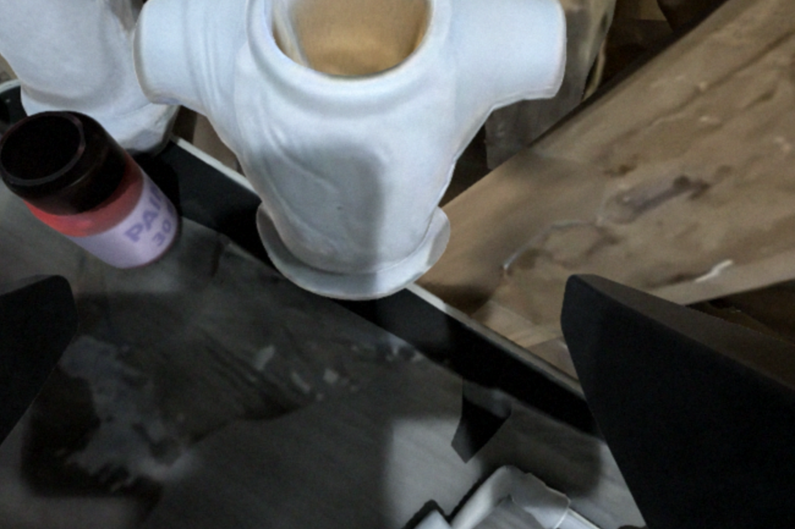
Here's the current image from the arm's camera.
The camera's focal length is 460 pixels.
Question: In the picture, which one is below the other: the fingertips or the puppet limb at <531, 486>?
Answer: The puppet limb at <531, 486>

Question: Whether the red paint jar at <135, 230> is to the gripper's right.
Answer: Nope

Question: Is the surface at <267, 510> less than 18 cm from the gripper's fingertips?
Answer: Yep

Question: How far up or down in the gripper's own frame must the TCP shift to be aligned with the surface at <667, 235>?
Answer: Down 4.3 cm

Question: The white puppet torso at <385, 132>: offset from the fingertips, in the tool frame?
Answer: Right 1.1 cm, up 2.4 cm and forward 3.4 cm

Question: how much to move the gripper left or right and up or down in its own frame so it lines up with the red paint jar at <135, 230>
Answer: Left 7.9 cm and down 1.7 cm

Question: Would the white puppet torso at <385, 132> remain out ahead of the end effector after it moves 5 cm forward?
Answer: Nope

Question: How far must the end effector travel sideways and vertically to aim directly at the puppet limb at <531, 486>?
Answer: Right 5.9 cm and down 9.0 cm

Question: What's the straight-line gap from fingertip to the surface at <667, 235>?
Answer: ~21.9 cm

